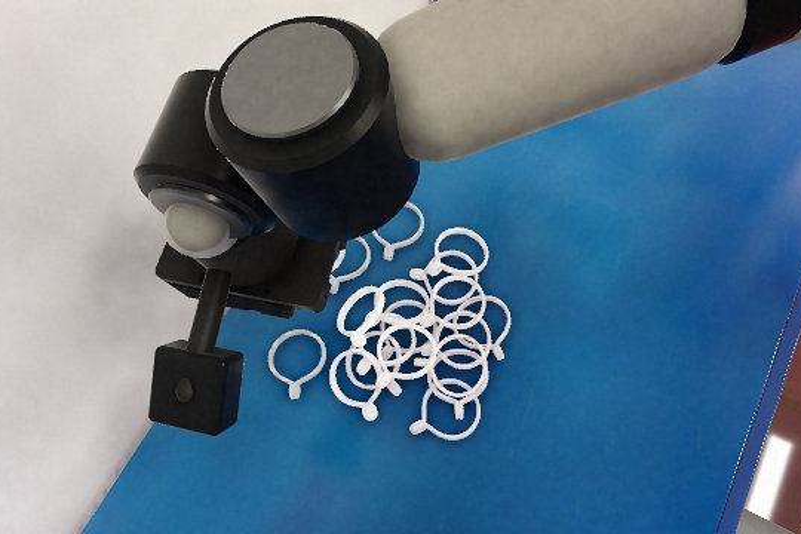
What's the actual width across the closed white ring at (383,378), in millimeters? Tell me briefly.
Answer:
Somewhere near 43 millimeters.
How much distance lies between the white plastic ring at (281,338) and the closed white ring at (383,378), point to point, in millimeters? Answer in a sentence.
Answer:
I'd say 100 millimeters.
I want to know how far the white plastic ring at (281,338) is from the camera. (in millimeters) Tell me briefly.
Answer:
Maybe 475 millimeters.
